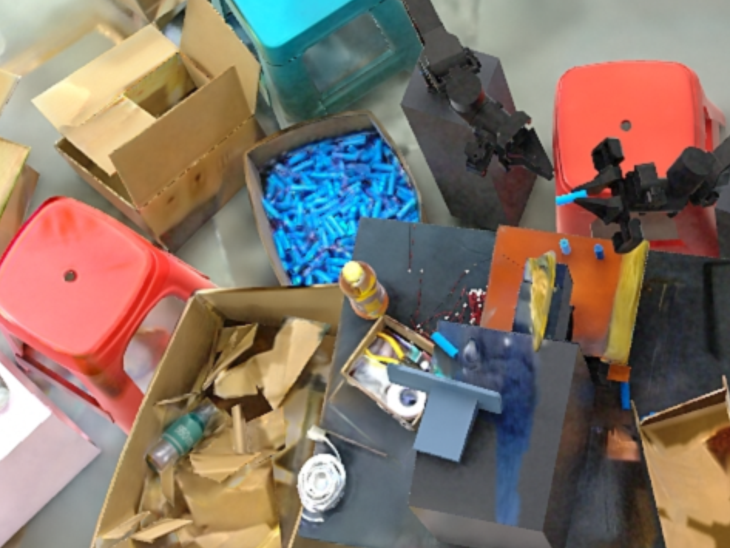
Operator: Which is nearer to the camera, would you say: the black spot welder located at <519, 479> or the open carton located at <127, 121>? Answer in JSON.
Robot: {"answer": "black spot welder"}
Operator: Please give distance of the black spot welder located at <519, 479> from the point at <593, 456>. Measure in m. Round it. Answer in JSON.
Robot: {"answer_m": 0.4}
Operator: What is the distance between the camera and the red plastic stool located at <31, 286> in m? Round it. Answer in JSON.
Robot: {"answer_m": 5.1}
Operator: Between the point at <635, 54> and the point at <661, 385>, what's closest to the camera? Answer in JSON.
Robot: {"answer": "point at <661, 385>"}
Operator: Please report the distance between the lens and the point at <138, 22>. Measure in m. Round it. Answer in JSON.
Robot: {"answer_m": 5.7}
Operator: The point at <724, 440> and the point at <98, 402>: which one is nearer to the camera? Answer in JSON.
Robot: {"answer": "point at <724, 440>"}
